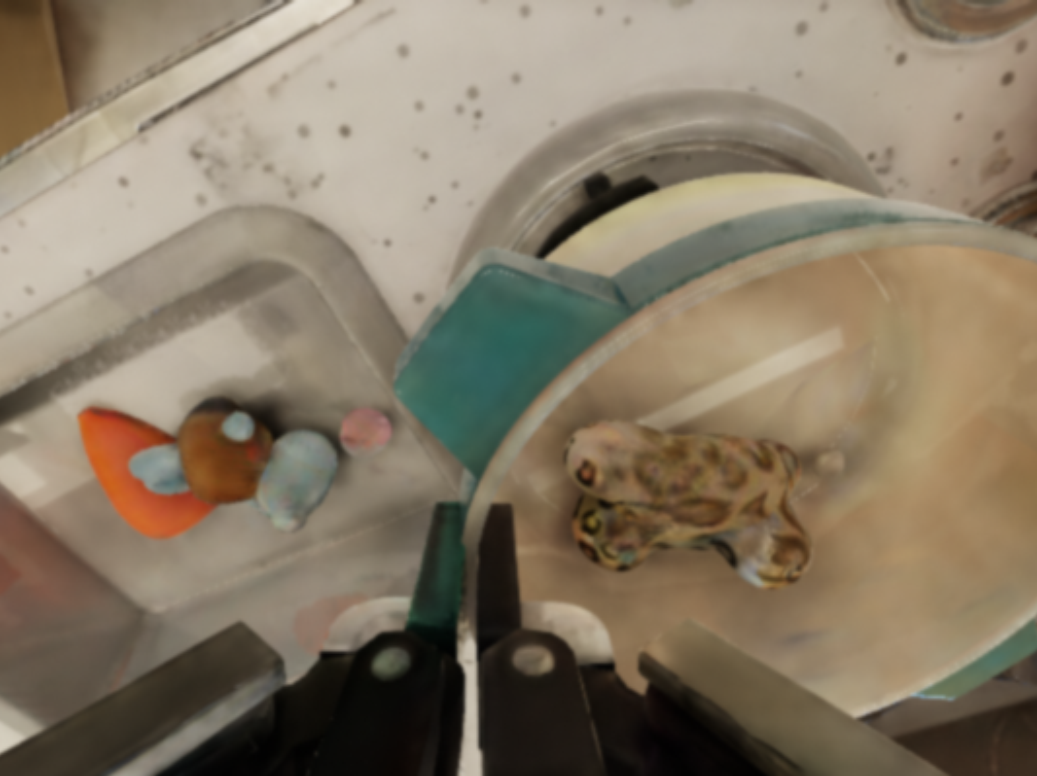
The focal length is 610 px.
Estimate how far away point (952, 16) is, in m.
0.142
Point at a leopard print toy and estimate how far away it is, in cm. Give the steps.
Pixel: (746, 494)
Edge pixels: (583, 492), (797, 516)
Apparent span = sqrt((797 - 583)^2 + (516 - 492)^2) = 215 px
Physical span: about 5.3 cm
Depth = focal length * physical span / apparent span = 610 * 5.3 / 215 = 15.0 cm
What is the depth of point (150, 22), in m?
0.615
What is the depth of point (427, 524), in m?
0.292
